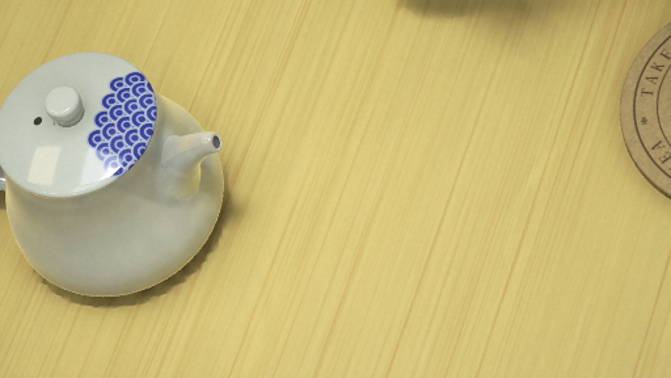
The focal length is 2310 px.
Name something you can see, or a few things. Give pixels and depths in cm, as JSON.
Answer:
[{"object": "white teapot lid", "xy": [80, 142], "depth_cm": 84.7}]

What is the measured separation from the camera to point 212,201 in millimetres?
887

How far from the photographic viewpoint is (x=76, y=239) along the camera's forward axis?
0.864m

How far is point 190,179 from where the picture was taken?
867 millimetres

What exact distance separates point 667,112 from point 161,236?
19.8 centimetres

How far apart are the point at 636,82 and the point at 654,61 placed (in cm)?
1.2

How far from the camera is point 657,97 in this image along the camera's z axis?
2.902ft

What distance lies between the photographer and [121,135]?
847mm

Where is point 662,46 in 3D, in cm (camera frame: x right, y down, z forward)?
(12.7, -5.5, 89.6)

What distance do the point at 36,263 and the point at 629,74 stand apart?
240 millimetres

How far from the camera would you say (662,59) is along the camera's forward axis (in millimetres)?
893

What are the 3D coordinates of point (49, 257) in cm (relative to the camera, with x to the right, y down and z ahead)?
(-10.9, 2.6, 87.7)

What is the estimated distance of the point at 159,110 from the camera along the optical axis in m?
0.866

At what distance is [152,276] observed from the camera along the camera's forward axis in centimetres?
88.0

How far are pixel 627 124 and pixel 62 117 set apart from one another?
214 mm
